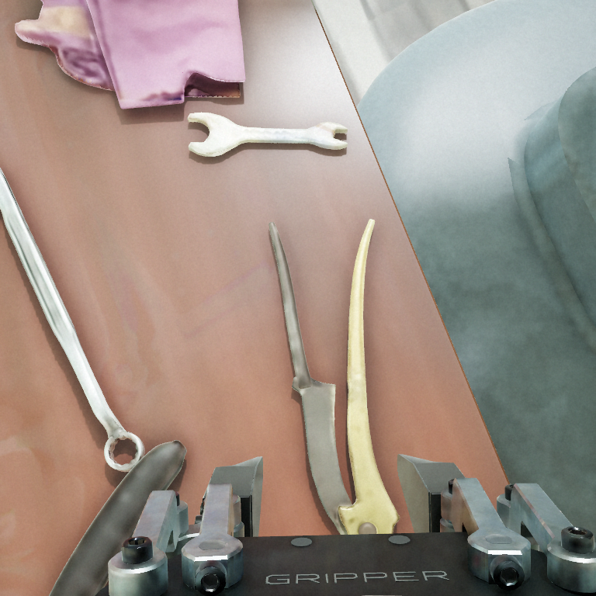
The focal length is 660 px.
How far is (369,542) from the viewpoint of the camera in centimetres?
13.5

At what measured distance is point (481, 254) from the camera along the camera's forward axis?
0.538m

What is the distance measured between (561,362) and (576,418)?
0.142 feet

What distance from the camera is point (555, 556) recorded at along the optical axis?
0.374 ft

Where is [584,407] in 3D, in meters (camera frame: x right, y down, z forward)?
(0.218, 0.084, 0.503)

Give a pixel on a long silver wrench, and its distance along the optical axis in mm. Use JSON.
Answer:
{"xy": [65, 323], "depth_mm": 304}

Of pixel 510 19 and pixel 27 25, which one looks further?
pixel 510 19

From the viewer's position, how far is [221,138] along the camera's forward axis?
13.38 inches

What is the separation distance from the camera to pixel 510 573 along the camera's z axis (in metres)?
0.114

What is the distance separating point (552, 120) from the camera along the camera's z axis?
0.502 m

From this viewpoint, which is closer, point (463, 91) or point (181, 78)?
point (181, 78)

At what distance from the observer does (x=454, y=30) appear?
0.616 m

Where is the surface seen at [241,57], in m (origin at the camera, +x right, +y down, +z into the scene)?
(-0.030, -0.127, 0.349)

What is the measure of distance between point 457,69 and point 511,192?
0.422 ft

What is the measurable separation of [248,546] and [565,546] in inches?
2.37

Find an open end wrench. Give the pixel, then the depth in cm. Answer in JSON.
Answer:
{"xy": [228, 131], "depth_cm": 34.1}

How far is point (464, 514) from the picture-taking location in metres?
0.141

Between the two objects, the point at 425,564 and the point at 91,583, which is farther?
the point at 91,583

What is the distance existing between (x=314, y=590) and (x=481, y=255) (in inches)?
17.91
